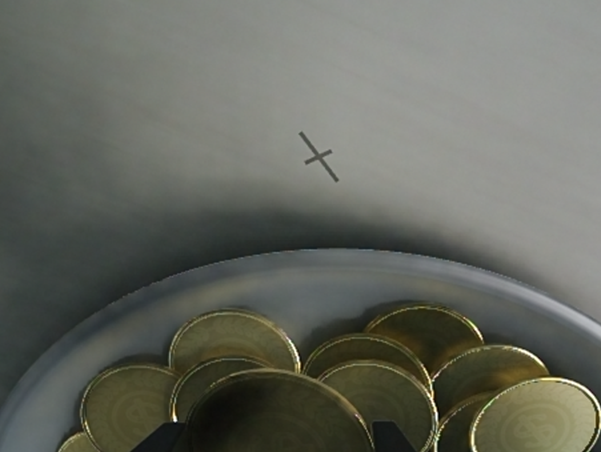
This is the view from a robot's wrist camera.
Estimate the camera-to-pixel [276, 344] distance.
12.0 centimeters.

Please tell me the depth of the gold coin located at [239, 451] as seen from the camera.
8.3 centimeters.

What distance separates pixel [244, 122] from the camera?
10.8 centimeters.

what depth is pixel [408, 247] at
11.3 centimeters.

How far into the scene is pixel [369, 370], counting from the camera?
11.4 centimeters.

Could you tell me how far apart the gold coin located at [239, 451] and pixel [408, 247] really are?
5.8 centimeters.

